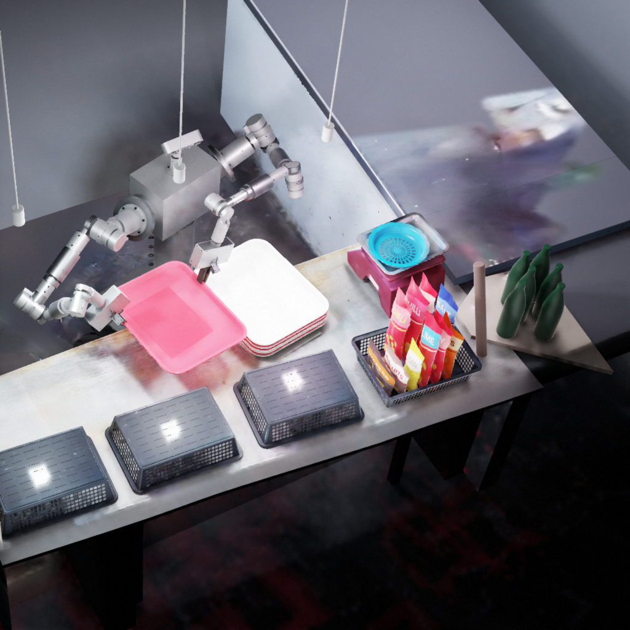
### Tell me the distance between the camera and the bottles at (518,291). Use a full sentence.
The bottles at (518,291) appear at a camera distance of 4.56 metres.

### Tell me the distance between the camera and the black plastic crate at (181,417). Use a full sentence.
The black plastic crate at (181,417) appears at a camera distance of 4.26 metres.

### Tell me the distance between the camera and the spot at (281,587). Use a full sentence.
The spot at (281,587) appears at a camera distance of 4.88 metres.

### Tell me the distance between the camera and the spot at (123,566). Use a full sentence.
The spot at (123,566) appears at a camera distance of 4.34 metres.

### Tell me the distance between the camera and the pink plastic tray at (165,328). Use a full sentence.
The pink plastic tray at (165,328) appears at a camera distance of 4.47 metres.

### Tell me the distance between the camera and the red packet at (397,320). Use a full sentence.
The red packet at (397,320) appears at a camera distance of 4.44 metres.

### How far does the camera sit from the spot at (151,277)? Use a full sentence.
In this image, the depth of the spot at (151,277) is roughly 4.61 metres.

